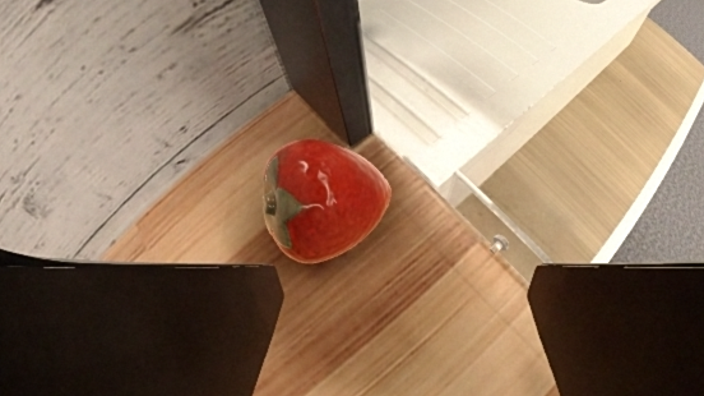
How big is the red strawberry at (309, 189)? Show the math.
Real size ≈ 4.0 cm
Endpoints: (273, 153), (360, 241)
Size in the image = √((360 - 273)² + (241 - 153)²) = 124 px
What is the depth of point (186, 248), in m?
0.133
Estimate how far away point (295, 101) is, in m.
0.159
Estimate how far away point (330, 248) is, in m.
0.107
